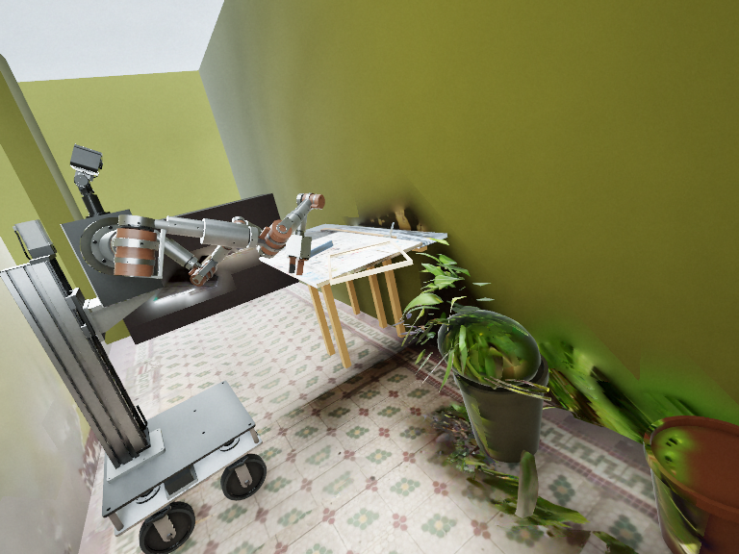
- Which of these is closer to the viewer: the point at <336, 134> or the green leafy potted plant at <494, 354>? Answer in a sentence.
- Depth-wise, of the point at <336, 134> and the green leafy potted plant at <494, 354>, the nearer is the green leafy potted plant at <494, 354>.
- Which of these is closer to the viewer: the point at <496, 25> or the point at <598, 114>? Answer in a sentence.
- Depth-wise, of the point at <496, 25> and the point at <598, 114>, the nearer is the point at <598, 114>.
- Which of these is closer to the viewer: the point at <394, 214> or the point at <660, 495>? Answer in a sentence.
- Depth-wise, of the point at <394, 214> and the point at <660, 495>, the nearer is the point at <660, 495>.
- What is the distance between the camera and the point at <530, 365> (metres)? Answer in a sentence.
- The point at <530, 365> lies at roughly 1.174 m from the camera.
